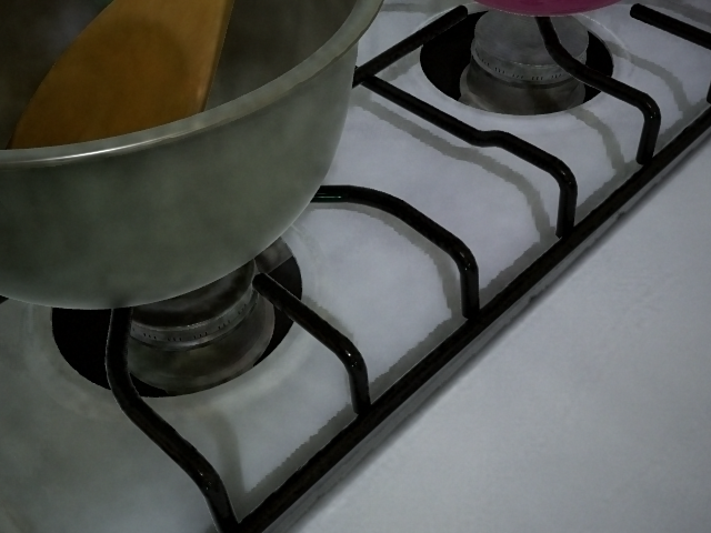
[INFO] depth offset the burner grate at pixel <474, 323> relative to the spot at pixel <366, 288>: -4.8cm
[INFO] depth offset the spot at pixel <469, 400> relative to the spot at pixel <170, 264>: 5.3cm
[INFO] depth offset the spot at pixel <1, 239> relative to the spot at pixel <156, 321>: -10.8cm
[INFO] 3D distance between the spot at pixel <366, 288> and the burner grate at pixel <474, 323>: 6.2cm
